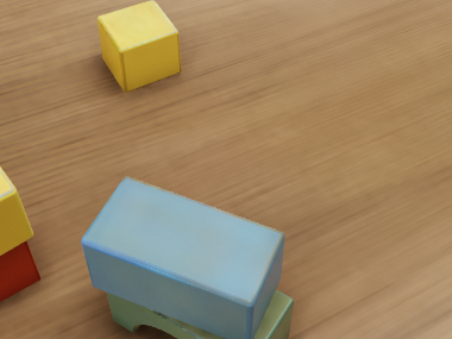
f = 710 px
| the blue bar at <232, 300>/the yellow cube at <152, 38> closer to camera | blue bar |
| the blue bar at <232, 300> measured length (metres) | 0.064 |
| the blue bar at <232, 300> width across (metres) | 0.040 |
